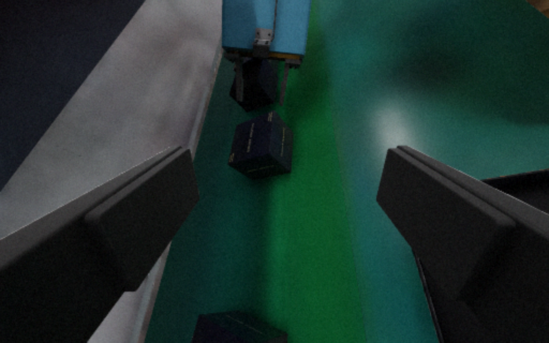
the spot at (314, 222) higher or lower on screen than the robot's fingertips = lower
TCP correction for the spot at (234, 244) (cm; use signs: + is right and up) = -9, -24
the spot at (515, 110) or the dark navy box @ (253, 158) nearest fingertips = dark navy box @ (253, 158)
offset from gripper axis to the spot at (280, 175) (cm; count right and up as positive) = 0, -13
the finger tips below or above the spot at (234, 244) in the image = above
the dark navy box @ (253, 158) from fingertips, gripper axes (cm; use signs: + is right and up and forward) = -5, -9, 24
